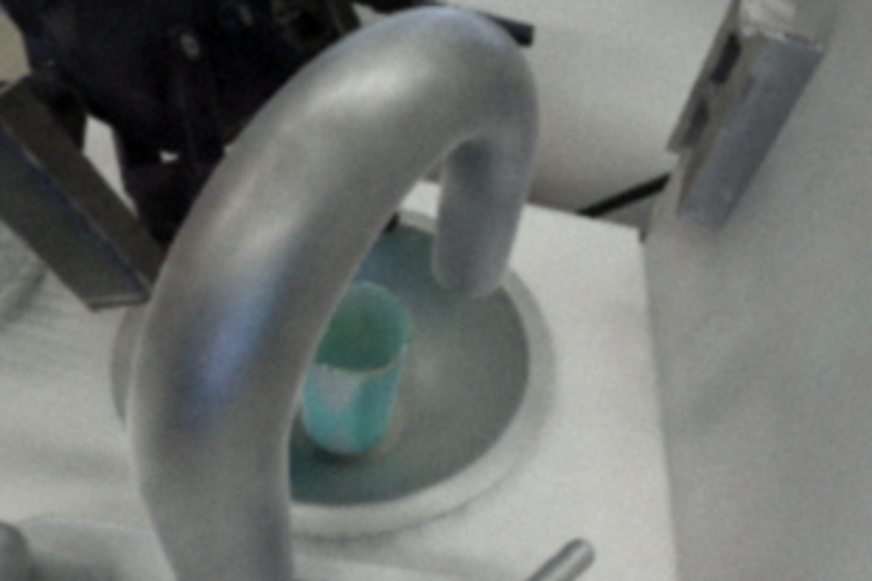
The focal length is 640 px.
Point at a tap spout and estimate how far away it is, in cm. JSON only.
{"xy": [421, 77], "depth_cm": 7.6}
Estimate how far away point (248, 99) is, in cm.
20.3
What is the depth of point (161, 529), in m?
0.08
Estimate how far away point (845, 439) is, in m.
0.14
